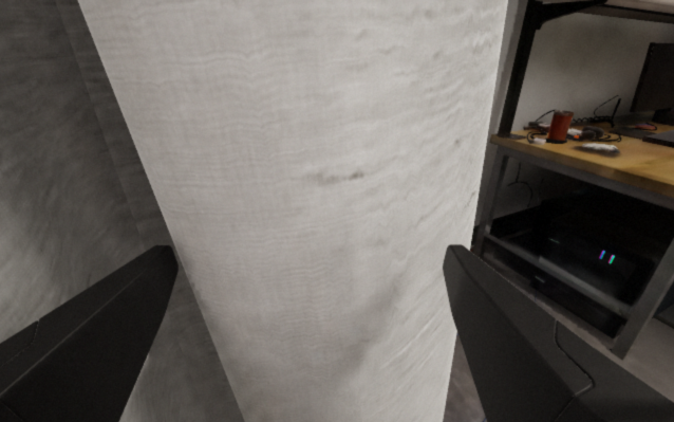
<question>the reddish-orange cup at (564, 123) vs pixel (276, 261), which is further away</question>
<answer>the reddish-orange cup at (564, 123)</answer>
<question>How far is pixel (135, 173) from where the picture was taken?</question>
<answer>15.9 centimetres</answer>
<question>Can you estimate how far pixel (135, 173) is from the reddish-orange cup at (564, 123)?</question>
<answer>192.4 centimetres</answer>
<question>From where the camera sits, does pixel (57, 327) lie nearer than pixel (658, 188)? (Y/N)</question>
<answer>Y</answer>
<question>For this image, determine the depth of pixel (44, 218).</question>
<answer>11.8 centimetres</answer>
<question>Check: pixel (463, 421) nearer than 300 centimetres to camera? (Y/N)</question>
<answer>Y</answer>
